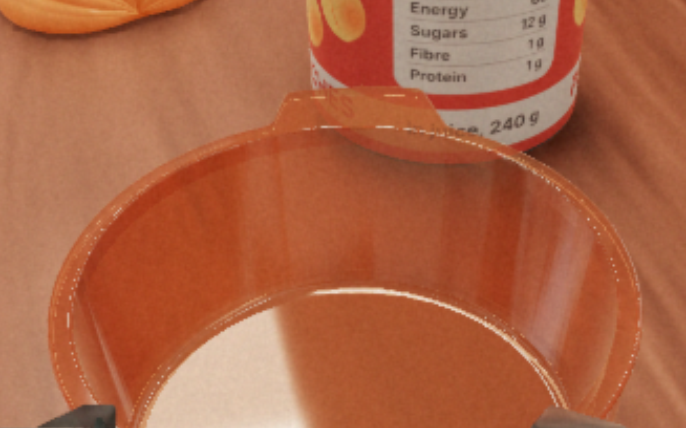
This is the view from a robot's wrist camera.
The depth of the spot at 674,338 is 20.9 cm.
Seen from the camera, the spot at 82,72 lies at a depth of 28.9 cm.
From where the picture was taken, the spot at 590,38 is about 29.5 cm away.
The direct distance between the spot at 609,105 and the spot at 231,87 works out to 9.2 cm.
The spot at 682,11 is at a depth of 30.5 cm.
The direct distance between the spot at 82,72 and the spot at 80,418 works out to 17.3 cm.
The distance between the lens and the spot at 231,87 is 28.2 cm.
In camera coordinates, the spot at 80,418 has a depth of 13.1 cm.
